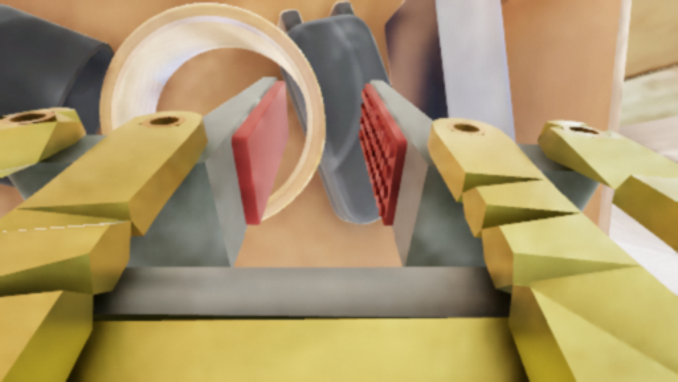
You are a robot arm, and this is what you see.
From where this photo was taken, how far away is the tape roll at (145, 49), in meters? 0.105 m
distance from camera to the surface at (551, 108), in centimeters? 15.1 cm
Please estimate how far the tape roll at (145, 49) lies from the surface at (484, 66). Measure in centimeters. 15.2 cm
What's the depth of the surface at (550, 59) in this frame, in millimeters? 158 mm
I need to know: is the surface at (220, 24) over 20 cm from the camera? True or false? false
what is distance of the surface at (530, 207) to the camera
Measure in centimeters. 2.6 cm
